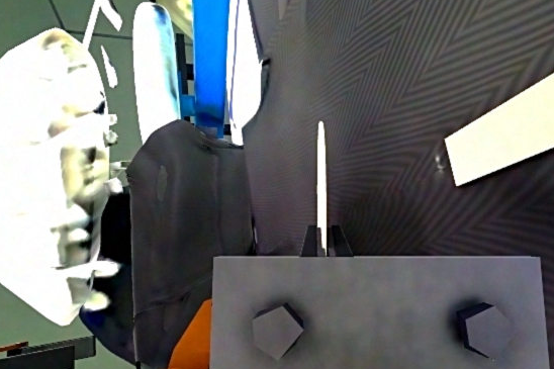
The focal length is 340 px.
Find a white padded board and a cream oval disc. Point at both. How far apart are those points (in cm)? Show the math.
White padded board: pixel (149, 42), depth ≈ 68.2 cm
Cream oval disc: pixel (324, 226), depth ≈ 13.2 cm
Difference in the image plane ≈ 47.3 cm
Depth difference = 68.2 - 13.2 = 55.0 cm
Distance = sqrt(difference in the image plane^2 + depth difference^2) = sqrt(47.3^2 + 55.0^2) = 72.5 cm
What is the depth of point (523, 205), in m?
0.14
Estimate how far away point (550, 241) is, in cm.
12.7
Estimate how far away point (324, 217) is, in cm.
13.2
